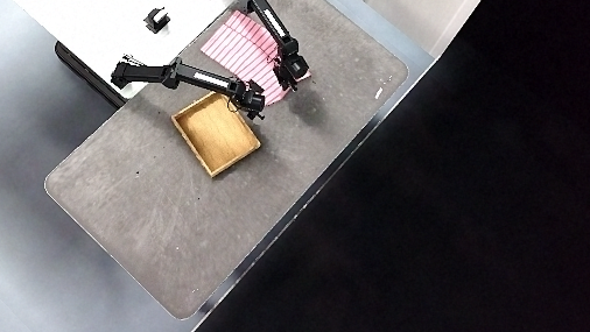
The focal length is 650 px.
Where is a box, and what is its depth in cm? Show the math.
Location: (213, 118)
Opposite edges: (194, 100), (236, 161)
Apparent span = √((236 − 194)² + (161 − 100)²) = 74 px
True span ≈ 30.3 cm
Distance = focal length × true span ÷ apparent span = 650 × 30.3 ÷ 74 = 266.1 cm
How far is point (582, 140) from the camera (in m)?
3.52
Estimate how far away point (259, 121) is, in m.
2.62
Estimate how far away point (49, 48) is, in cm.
348.0
